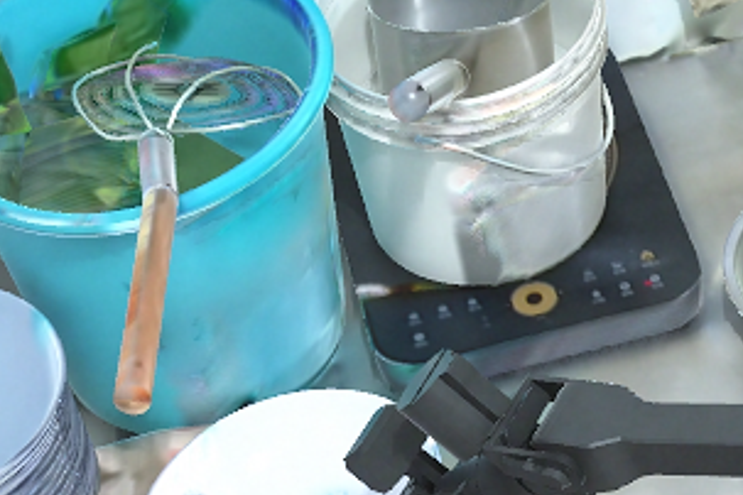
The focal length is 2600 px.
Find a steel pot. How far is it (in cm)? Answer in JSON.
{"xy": [491, 11], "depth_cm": 226.3}
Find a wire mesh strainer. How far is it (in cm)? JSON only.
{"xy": [160, 202], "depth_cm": 192.4}
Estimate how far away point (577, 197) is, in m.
2.210
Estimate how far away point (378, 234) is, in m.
2.258
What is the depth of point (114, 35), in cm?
219.9
